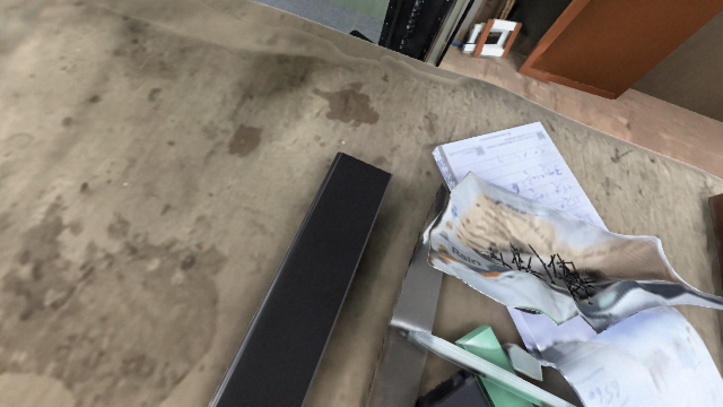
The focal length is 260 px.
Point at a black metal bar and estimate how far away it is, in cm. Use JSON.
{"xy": [280, 367], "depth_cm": 13.2}
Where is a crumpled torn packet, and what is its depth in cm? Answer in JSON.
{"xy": [473, 225], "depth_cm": 17.0}
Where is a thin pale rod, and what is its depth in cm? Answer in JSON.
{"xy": [502, 375], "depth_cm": 14.7}
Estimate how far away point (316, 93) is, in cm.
21.4
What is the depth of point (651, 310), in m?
0.183
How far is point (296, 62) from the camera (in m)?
0.221
